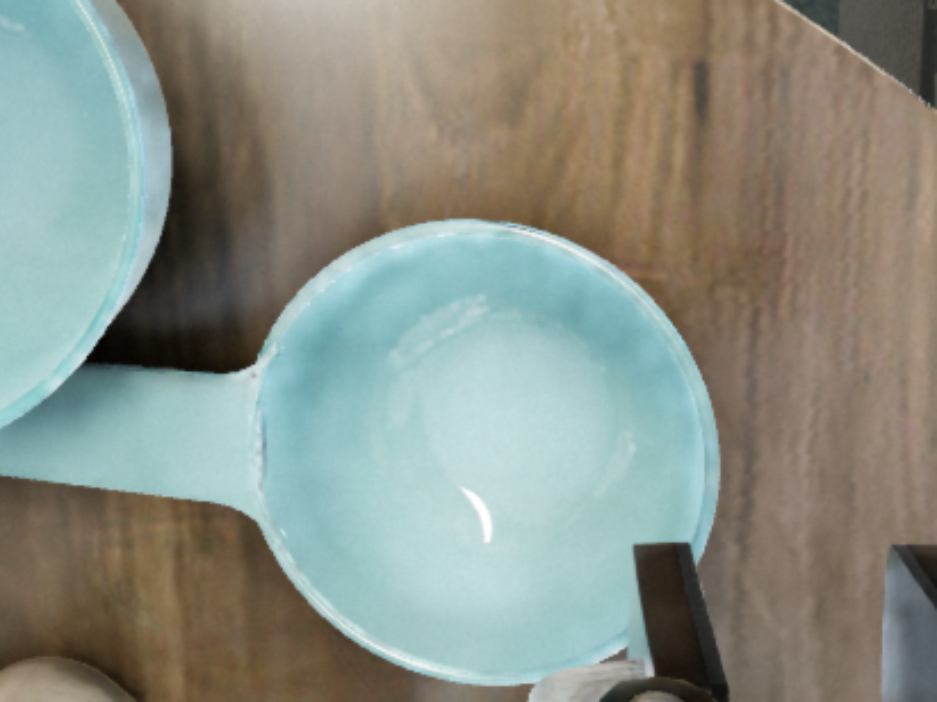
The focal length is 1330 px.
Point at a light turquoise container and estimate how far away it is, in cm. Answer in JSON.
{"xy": [388, 459], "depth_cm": 26.0}
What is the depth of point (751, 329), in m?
0.26
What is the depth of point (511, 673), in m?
0.23
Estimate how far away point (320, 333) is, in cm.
24.3
